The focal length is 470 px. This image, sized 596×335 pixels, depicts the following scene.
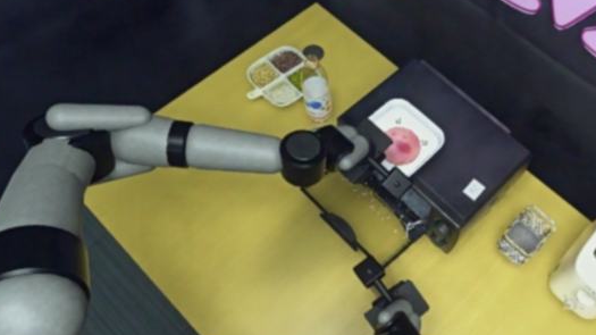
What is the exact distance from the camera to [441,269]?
1007 millimetres

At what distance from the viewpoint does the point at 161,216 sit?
116.1 centimetres

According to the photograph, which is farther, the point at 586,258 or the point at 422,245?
the point at 422,245

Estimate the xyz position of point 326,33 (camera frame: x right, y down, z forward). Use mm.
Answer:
(91, -371, 1348)

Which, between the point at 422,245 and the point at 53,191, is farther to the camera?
the point at 422,245

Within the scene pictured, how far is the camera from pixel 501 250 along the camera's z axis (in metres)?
0.976

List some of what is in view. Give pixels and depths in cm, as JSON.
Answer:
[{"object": "clear bottle", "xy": [316, 110], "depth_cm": 115.0}, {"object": "white square dish", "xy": [420, 126], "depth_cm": 93.1}, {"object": "white divided plate", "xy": [251, 68], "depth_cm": 130.3}, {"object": "silver wire basket", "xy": [521, 242], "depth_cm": 99.7}]

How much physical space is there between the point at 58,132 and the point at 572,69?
2.983ft

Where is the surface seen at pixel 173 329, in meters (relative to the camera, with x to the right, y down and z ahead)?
(-0.415, 0.575, 1.795)

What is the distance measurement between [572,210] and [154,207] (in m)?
0.974

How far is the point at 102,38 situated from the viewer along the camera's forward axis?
1653 millimetres

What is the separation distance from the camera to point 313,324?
39.33 inches

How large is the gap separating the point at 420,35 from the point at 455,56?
0.382 ft

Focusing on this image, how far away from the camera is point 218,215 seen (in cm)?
114.3

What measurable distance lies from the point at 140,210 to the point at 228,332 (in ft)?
1.154

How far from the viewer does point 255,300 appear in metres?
1.041

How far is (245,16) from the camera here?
1815 millimetres
